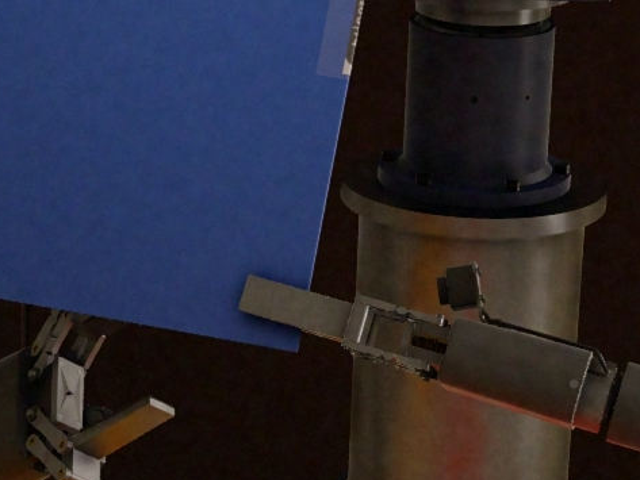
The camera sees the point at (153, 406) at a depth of 1.77 m.
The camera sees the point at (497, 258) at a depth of 2.02 m.
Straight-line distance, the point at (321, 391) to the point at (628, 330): 0.39 m.
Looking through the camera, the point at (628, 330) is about 3.68 m away.
